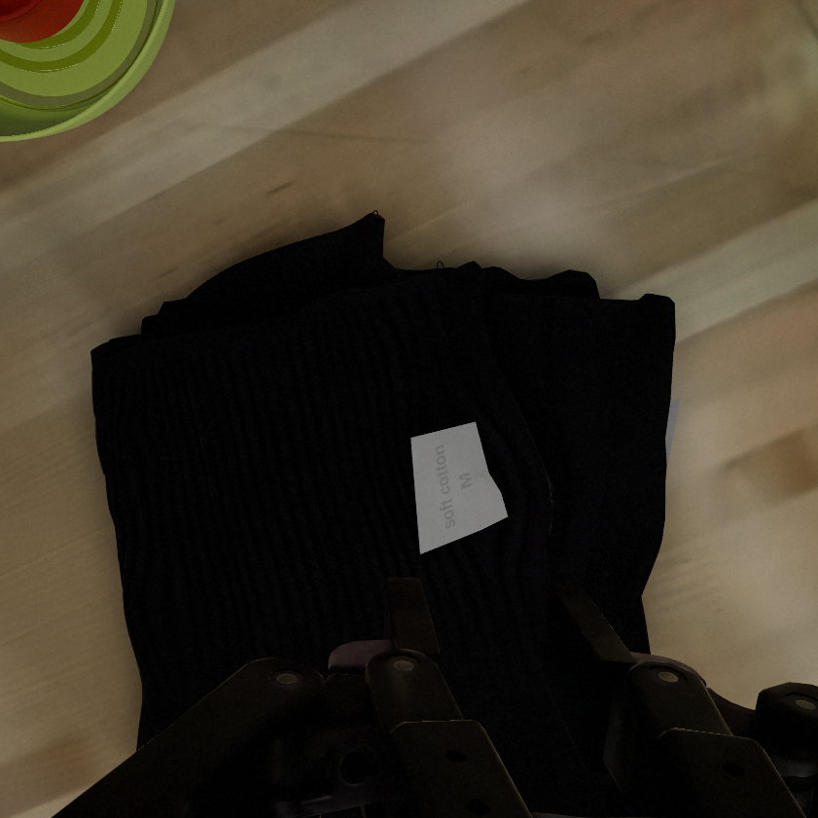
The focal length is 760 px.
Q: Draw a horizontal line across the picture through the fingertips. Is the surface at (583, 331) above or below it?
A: above
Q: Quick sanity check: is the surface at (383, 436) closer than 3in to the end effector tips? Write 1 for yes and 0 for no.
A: 0
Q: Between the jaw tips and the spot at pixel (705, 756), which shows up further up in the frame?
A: the jaw tips
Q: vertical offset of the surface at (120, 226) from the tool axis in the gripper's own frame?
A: up: 3.6in
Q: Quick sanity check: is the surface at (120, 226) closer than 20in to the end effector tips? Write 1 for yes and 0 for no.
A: 1
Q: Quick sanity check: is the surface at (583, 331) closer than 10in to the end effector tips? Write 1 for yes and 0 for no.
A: 1
